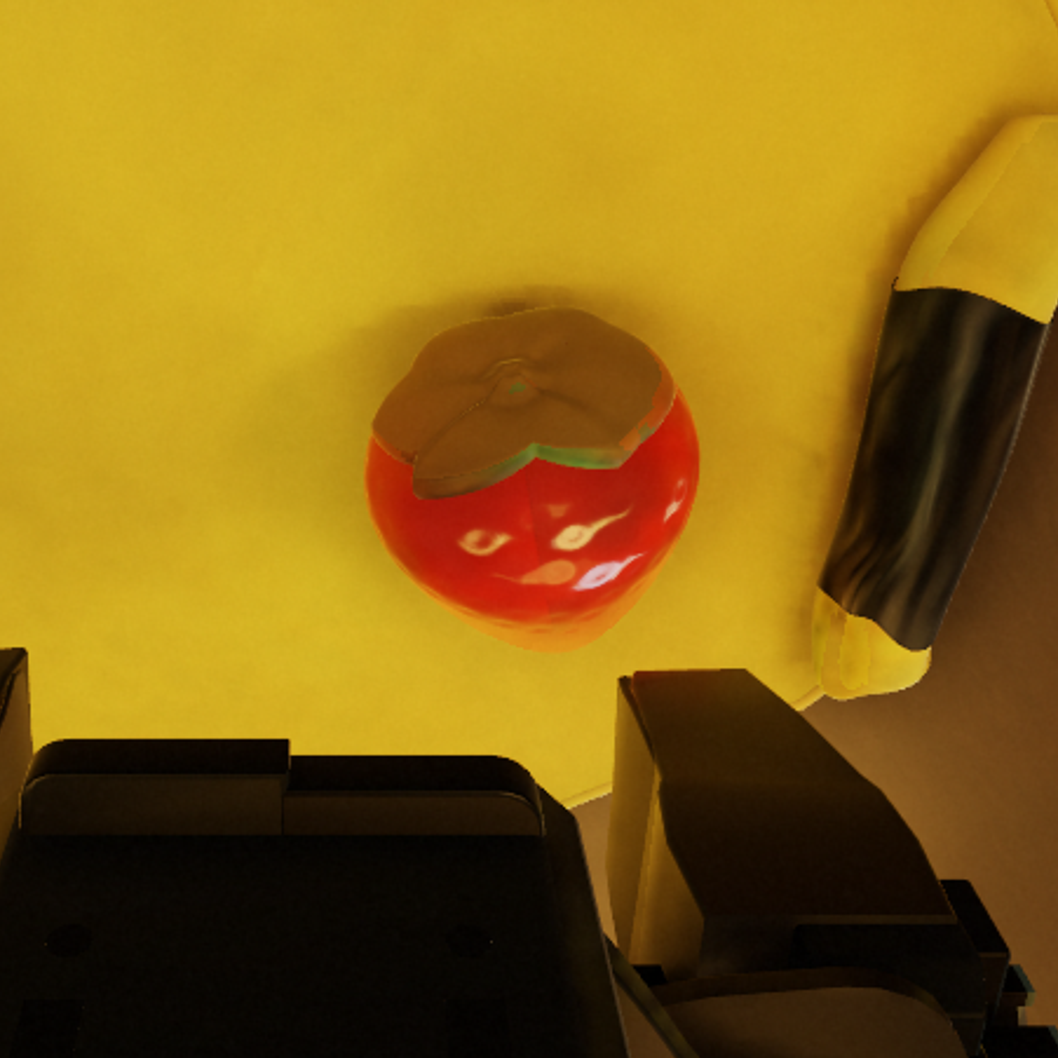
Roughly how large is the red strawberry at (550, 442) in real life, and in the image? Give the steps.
Physical size ≈ 4.0 cm
Endpoints: (441, 606), (625, 330)
Size in pixels = √((625 − 441)² + (606 − 330)²) = 332 px
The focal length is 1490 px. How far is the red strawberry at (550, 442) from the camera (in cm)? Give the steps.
Depth = focal length × physical size ÷ size in pixels = 1490 × 4.0 ÷ 332 = 18.0 cm
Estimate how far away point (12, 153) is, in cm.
19.2
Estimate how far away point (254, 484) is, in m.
0.212
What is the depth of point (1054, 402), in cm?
20.4
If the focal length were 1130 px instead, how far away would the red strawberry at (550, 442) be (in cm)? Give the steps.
Depth = focal length × physical size ÷ size in pixels = 1130 × 4.0 ÷ 332 = 13.6 cm
